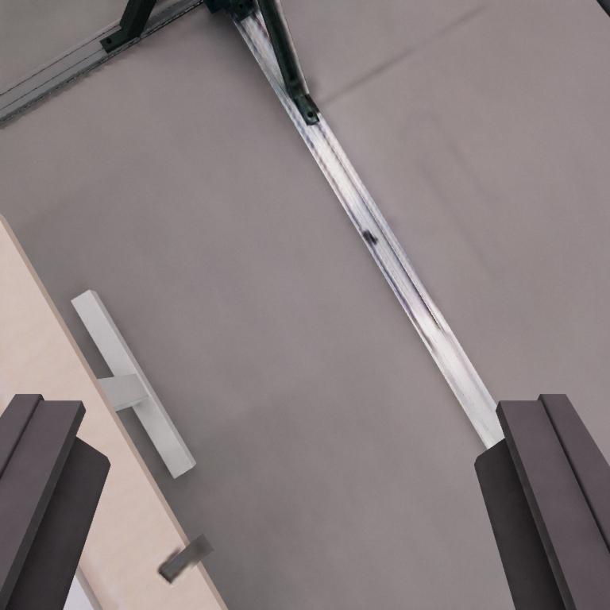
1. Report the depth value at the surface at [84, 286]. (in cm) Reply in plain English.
The estimated depth of the surface at [84, 286] from the camera is 118.2 cm.
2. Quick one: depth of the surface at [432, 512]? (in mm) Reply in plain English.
The surface at [432, 512] lies at roughly 1137 mm from the camera.
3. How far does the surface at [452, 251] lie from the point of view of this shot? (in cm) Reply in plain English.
Measured from the camera, the surface at [452, 251] is 118.9 cm away.
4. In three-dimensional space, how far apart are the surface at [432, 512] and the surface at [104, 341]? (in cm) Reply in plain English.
The Euclidean distance from the surface at [432, 512] to the surface at [104, 341] measures 83.7 cm.
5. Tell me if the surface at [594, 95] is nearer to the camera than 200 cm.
yes
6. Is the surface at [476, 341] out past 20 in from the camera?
yes
